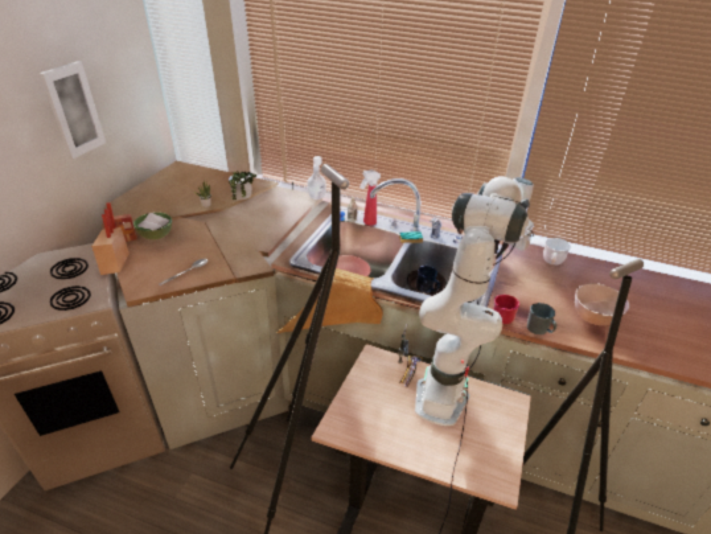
Q: The drawer located at x=682, y=409 vs the corner cabinet door located at x=217, y=354: is the first one nearer the camera? Yes or no?
A: Yes.
Q: Distance from the drawer located at x=682, y=409 to the corner cabinet door located at x=217, y=354? Tell me briefly.
A: Best guess: 6.0 feet.
Q: Where along the depth axis is the surface at x=131, y=505, counting from the camera? Tell me briefly.
A: Estimated at 7.2 feet.
Q: Range to the surface at x=691, y=510? Tell me briefly.
A: I'd estimate 6.4 feet.
Q: please estimate depth for the surface at x=377, y=325
Tell me briefly.
A: Close to 6.7 feet.
Q: If I'm looking through this camera, how far away is the surface at x=138, y=157? Tell me briefly.
A: About 8.5 feet from the camera.
Q: How far does the surface at x=114, y=87 lie from the point of view of this shot? Tell me briefly.
A: Looks like 7.8 feet.
